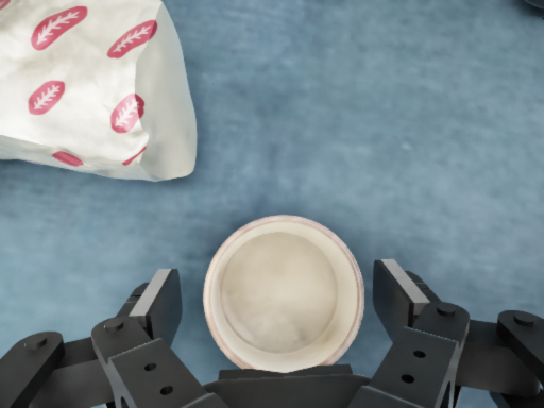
Along the camera's viewing axis, point (105, 325) is 10.5 cm out.
Comparing how far point (388, 377) and point (152, 46) are from the camera, the nearer is point (388, 377).
Point (69, 26) lies at roughly 14.4 cm from the camera.
Between point (306, 111) and point (9, 357), the object deeper in the scene is point (306, 111).
